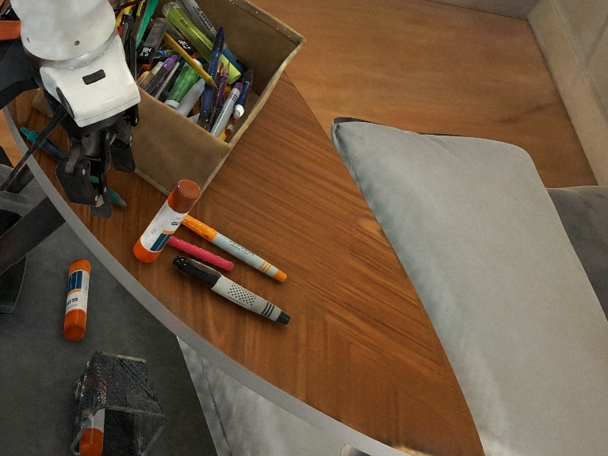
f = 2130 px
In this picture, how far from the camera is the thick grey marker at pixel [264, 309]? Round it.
2.2 m
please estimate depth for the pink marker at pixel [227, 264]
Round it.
2.2 m
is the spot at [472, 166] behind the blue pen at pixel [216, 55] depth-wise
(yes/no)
Yes
